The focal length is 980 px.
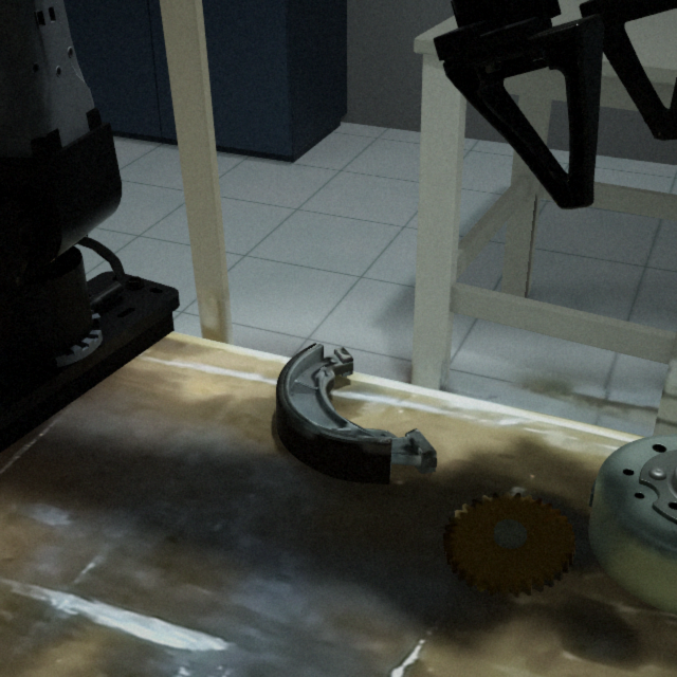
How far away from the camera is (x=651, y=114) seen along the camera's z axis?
466 millimetres

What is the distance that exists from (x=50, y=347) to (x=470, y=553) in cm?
29.0

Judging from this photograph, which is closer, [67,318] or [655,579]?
[655,579]

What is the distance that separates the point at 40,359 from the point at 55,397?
26 millimetres

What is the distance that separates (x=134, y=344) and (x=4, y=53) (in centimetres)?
22.1

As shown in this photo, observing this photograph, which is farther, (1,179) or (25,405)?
(25,405)

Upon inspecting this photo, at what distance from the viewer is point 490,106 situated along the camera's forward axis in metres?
0.39

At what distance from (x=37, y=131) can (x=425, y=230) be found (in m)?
1.18

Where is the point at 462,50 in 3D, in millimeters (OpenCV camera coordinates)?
(49, -113, 384)

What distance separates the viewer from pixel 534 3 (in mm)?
376

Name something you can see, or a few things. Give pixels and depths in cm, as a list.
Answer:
- brake shoe [318,441]: 55.1 cm
- small off-white table [436,294]: 170.6 cm
- yellow gear [528,543]: 48.2 cm

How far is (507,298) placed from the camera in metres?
1.66

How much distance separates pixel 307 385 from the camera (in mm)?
600

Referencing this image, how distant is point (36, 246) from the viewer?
55.5 cm

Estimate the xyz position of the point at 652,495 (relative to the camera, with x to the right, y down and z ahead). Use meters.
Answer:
(0.156, 0.078, 0.488)

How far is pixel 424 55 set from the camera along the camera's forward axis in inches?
59.64

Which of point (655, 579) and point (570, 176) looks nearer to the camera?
point (570, 176)

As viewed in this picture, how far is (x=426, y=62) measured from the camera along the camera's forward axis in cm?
151.8
